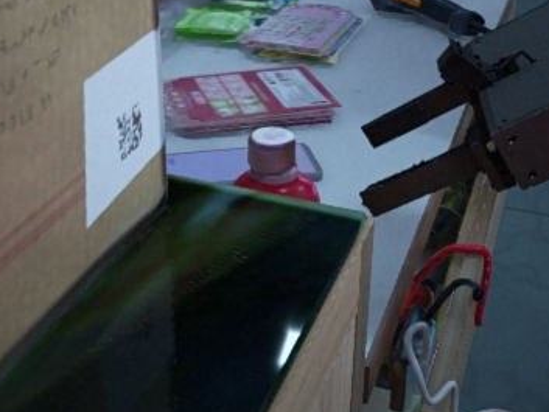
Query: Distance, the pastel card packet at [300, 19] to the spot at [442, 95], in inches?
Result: 24.1 inches
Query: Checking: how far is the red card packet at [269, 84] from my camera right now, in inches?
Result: 41.1 inches
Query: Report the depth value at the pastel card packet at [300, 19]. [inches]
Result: 48.9 inches
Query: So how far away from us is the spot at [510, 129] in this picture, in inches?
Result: 20.8 inches
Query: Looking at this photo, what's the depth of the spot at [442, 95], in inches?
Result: 26.1 inches
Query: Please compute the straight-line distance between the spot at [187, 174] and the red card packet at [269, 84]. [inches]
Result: 9.1 inches
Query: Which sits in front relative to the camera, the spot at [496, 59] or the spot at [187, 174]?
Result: The spot at [496, 59]
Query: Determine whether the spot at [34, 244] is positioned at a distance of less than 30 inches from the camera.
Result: Yes
